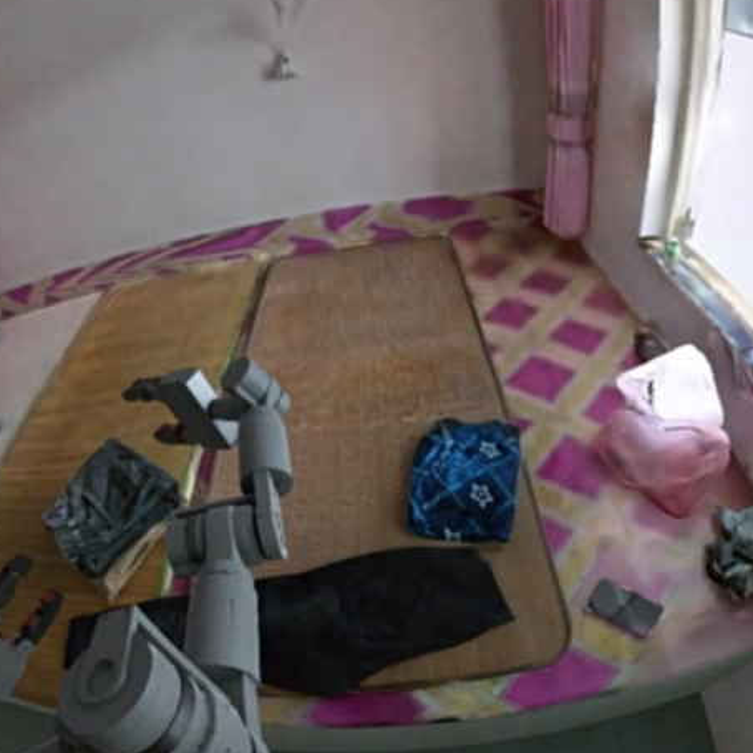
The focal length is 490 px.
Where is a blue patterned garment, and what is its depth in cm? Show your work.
Position in the image: (460, 493)
Edges: (411, 474), (517, 486)
Apparent size = √((517 - 411)² + (486 - 474)²) = 107 px
Physical size ≈ 23.7 cm
Depth = focal length · physical size / apparent size = 490 · 23.7 / 107 = 108.5 cm
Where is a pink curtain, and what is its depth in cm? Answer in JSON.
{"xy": [574, 65], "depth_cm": 125.2}
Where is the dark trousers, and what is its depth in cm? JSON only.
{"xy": [372, 601], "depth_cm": 89.9}
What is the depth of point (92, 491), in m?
1.026
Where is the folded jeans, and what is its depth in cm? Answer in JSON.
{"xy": [102, 485], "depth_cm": 104.2}
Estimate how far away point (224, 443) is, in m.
0.916
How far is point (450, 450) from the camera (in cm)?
112.1
